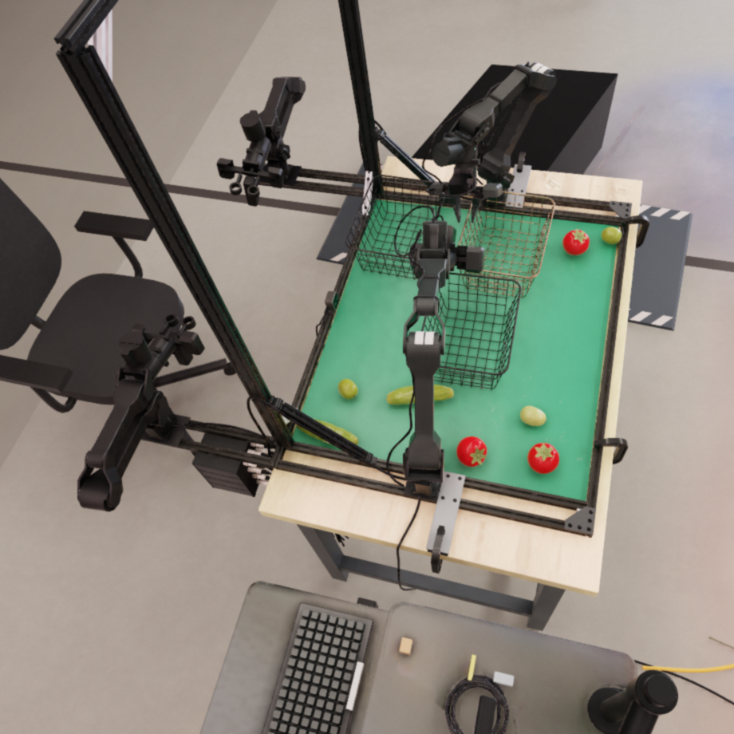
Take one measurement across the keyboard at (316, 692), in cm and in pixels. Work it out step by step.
Real span ≈ 16.2 cm
Endpoints: (276, 683), (354, 702)
Apparent span = sqrt((354 - 276)^2 + (702 - 683)^2) = 80 px
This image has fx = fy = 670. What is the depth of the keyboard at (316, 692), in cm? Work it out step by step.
Distance = focal length * real span / apparent span = 670 * 16.2 / 80 = 135.7 cm
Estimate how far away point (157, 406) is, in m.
1.607
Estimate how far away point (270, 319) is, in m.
2.820
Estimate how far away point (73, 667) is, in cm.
219.6
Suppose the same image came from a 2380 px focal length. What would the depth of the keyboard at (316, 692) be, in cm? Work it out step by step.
Distance = focal length * real span / apparent span = 2380 * 16.2 / 80 = 481.9 cm
